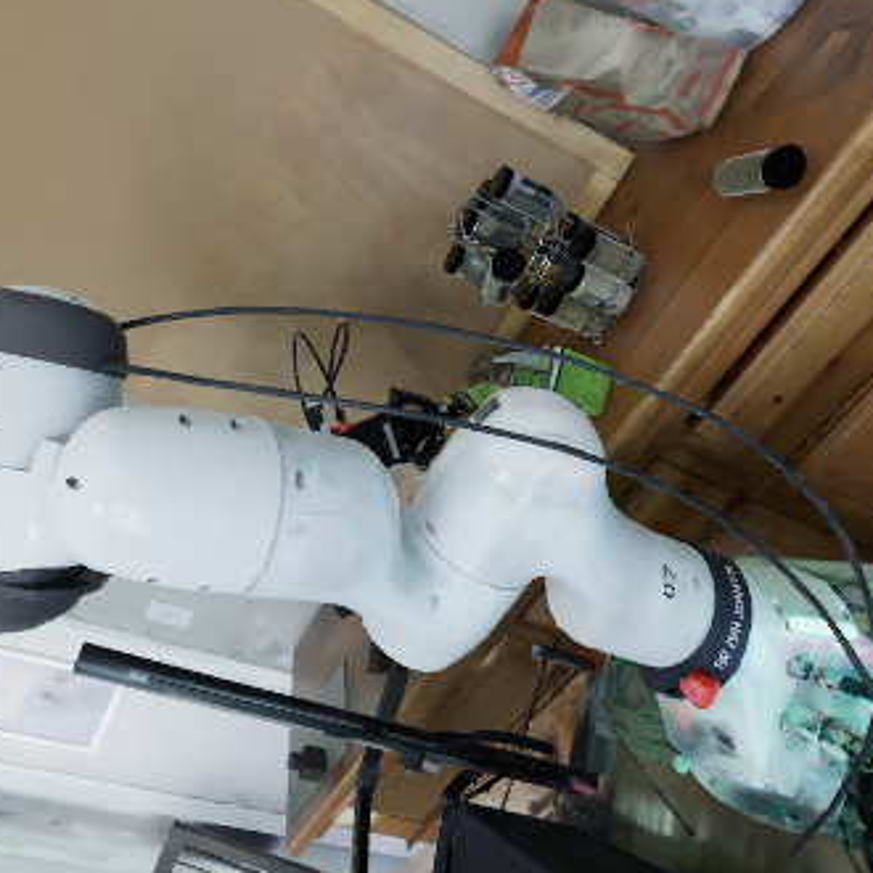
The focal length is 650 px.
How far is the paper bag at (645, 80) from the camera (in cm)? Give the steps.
Actual span ≈ 31.0 cm
Opposite edges: (508, 39), (721, 104)
Span in pixels = √((721 − 508)² + (104 − 39)²) = 223 px
Depth = focal length × actual span / span in pixels = 650 × 31.0 / 223 = 90.4 cm
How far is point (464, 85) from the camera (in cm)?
96.3
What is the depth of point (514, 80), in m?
0.920
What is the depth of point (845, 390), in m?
0.839
